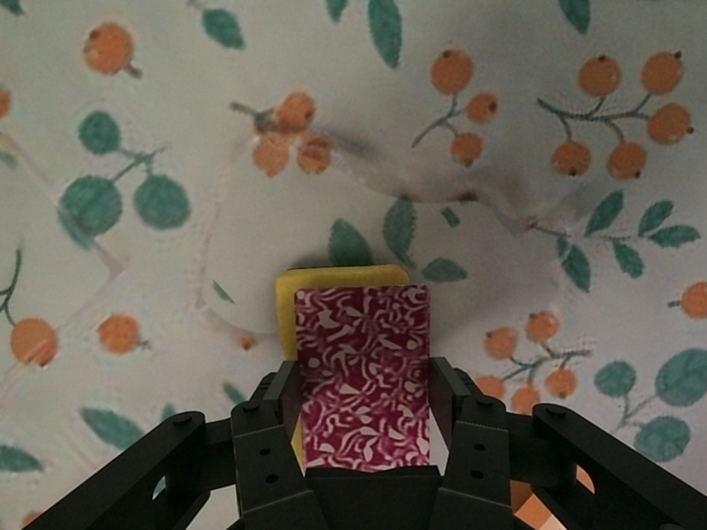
Q: Is pixel (330, 246) less than 4 inches out from the lens? (yes/no)
A: No.
Q: Which is the more faraway one, pixel (241, 264) or pixel (184, 417)? Tell me briefly.
A: Given pixel (241, 264) and pixel (184, 417), the farther one from the lens is pixel (241, 264).
Q: Camera-to-pixel (131, 427) range? Tell me briefly.
A: The camera sees pixel (131, 427) at a depth of 7.8 inches.
Q: What distance separates pixel (114, 103) from the camera? Tell me briefly.
A: Measured from the camera, pixel (114, 103) is 7.1 inches away.
